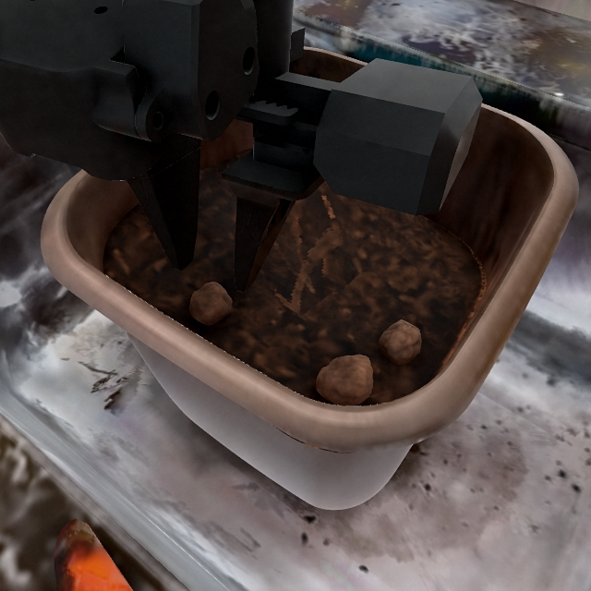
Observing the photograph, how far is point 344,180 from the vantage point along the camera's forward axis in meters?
0.16

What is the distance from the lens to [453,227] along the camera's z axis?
0.32 meters

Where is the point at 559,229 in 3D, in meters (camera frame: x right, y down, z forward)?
(0.111, -0.028, 0.223)

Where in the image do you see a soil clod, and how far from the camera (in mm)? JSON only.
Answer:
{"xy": [203, 310], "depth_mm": 250}

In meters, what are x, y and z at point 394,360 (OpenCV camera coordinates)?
(0.047, 0.031, 0.249)

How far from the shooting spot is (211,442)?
37.8 cm

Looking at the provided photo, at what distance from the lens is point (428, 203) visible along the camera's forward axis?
6.02 inches

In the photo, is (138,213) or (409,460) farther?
(409,460)

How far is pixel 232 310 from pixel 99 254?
70mm

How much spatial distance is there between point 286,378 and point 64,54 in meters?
0.16

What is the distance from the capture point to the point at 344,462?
8.92 inches

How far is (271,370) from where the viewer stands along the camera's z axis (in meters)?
0.24

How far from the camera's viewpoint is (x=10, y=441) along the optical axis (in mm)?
181

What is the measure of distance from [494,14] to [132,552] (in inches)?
14.54

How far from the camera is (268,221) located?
198mm

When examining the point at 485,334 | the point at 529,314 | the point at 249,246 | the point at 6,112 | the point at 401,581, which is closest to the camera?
the point at 6,112

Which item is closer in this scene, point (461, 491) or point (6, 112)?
point (6, 112)

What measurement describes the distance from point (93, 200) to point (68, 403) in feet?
0.63
